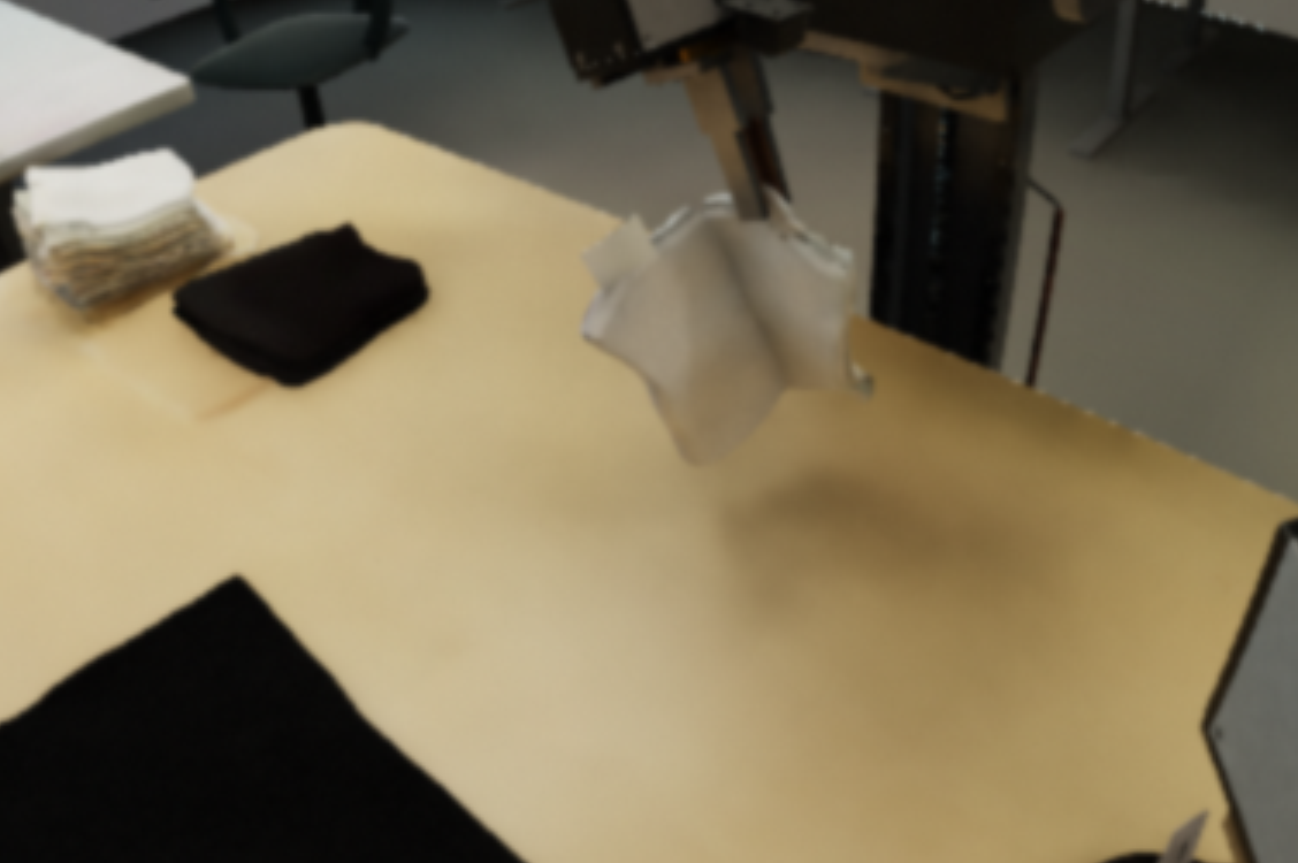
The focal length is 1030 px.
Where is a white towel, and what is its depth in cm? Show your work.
Position in the image: (726, 357)
Opposite edges: (621, 360), (855, 266)
Size in the image = √((855 − 621)² + (360 − 266)²) = 252 px
Physical size ≈ 12.9 cm
Distance from the camera = focal length × physical size ÷ size in the image = 1030 × 12.9 ÷ 252 = 52.7 cm
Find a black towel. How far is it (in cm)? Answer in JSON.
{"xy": [160, 857], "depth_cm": 42.6}
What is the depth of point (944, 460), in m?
0.631
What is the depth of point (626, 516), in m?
0.623
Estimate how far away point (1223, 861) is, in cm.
36.8
